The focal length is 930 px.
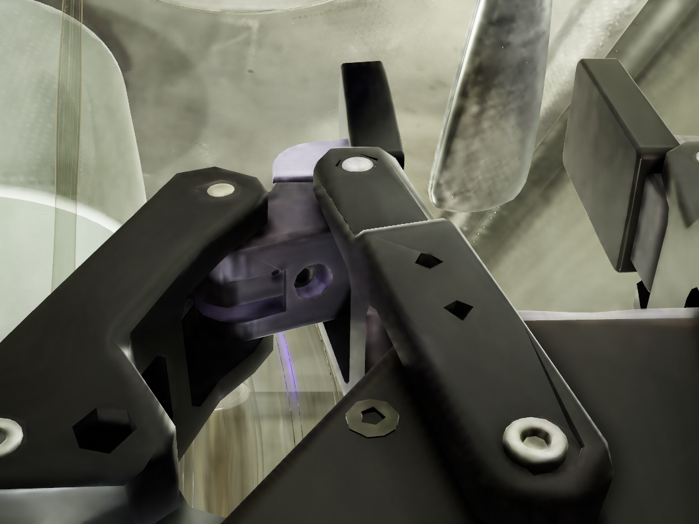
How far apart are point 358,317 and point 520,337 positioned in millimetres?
26

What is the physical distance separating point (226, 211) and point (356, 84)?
0.159 feet

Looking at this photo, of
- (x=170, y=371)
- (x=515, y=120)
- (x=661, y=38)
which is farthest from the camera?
(x=661, y=38)

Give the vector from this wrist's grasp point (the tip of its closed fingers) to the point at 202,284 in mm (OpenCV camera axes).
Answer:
(-42, 31, -49)

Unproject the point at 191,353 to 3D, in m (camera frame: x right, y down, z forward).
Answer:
(-0.022, 0.012, 0.126)

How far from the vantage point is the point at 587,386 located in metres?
0.093

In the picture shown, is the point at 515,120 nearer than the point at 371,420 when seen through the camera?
No

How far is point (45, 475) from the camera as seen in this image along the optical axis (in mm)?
79

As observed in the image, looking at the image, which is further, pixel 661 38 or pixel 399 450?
pixel 661 38

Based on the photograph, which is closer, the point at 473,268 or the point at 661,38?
the point at 473,268

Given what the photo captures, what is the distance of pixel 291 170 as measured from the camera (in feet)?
0.443

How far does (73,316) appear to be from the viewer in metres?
0.097

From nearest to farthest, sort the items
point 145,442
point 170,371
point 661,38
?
point 145,442, point 170,371, point 661,38

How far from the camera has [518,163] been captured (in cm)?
17.9

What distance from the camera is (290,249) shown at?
0.396 feet

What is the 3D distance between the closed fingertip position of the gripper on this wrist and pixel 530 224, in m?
0.182

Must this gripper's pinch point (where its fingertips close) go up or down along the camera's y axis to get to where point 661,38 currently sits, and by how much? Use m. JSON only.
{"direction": "up", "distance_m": 0.035}

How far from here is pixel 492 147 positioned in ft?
0.573

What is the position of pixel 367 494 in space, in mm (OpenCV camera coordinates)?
(2, 20, 81)

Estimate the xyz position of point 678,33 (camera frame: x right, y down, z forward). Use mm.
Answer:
(91, -63, 258)

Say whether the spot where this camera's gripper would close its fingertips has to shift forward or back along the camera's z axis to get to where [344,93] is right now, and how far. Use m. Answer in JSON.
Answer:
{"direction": "back", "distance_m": 0.019}

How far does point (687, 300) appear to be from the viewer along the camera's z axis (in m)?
0.109

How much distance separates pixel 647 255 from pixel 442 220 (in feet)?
0.149

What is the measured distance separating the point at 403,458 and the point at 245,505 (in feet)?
0.049

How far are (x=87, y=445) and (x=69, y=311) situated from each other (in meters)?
0.018

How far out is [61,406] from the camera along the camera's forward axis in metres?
0.086
